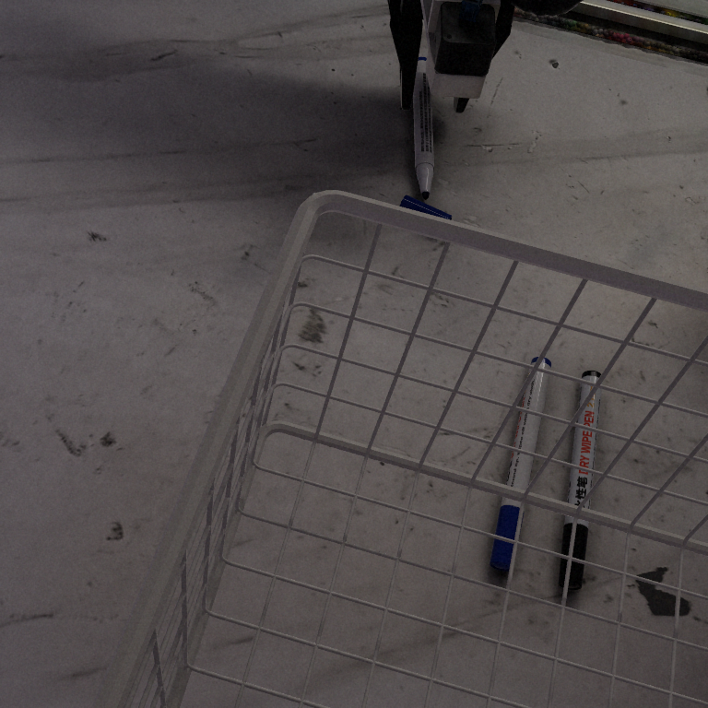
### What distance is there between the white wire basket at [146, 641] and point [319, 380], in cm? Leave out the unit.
46.6

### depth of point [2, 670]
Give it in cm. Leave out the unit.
50.3

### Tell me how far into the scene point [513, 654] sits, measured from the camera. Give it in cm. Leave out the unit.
52.6

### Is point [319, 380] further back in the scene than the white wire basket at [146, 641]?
yep

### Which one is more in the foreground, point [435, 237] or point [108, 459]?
point [435, 237]

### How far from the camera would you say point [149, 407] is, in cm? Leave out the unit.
58.2

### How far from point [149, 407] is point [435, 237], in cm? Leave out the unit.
43.1

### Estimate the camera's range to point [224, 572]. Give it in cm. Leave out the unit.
53.6

